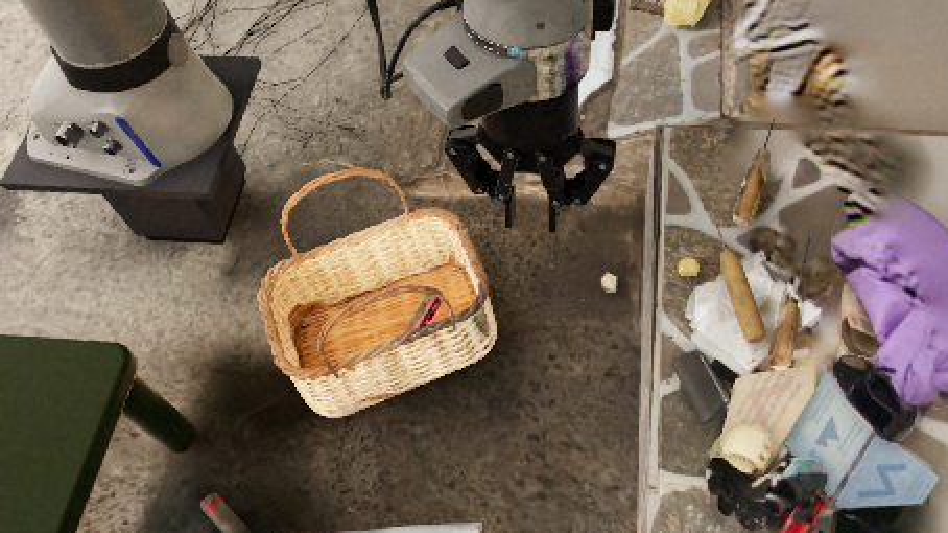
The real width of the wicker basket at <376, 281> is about 0.230 m.
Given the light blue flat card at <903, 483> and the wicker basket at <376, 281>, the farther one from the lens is the wicker basket.
